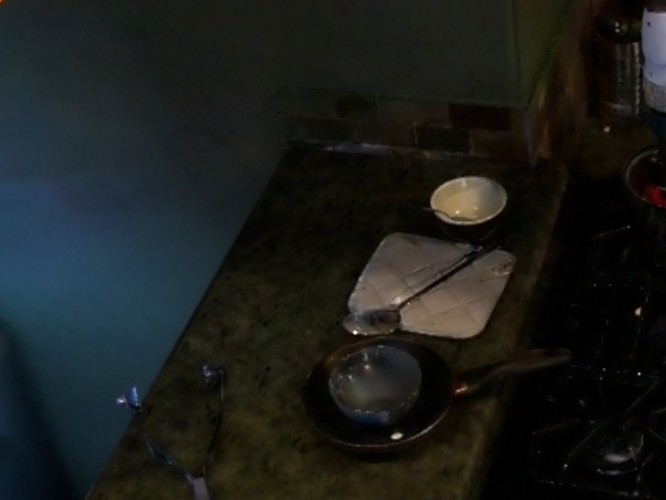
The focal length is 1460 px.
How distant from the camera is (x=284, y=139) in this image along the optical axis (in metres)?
2.458

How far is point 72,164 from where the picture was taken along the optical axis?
8.756 ft

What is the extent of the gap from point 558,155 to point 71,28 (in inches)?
33.49

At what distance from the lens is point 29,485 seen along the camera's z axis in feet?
10.171

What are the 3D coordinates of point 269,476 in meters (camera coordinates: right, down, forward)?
(-0.079, 0.286, 1.892)

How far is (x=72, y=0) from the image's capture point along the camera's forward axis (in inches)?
95.57

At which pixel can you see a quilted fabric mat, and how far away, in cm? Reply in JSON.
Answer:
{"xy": [404, 257], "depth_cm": 217.9}

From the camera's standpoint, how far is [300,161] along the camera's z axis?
2427 mm

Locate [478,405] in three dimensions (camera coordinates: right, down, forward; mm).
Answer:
(193, 204, 1936)

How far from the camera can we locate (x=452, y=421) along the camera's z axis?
75.65 inches

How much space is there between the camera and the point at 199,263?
2726 millimetres

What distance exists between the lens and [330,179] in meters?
2.375

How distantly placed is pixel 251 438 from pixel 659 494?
0.548m
